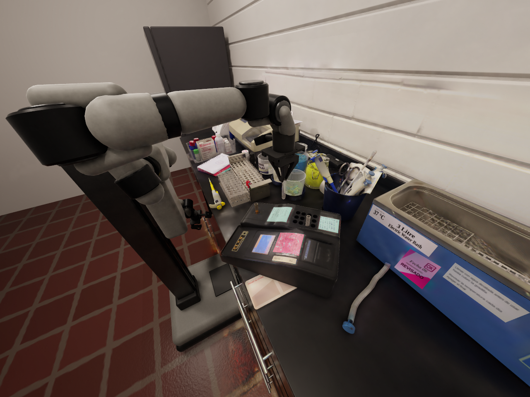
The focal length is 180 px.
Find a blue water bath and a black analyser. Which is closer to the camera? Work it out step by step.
Blue water bath: at (483, 280), depth ≈ 32.9 cm
Black analyser: at (299, 256), depth ≈ 44.5 cm
Comparison: 32.9 < 44.5
Answer: blue water bath
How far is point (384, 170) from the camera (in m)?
0.824
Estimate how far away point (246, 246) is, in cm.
52.8
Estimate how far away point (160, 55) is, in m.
1.640
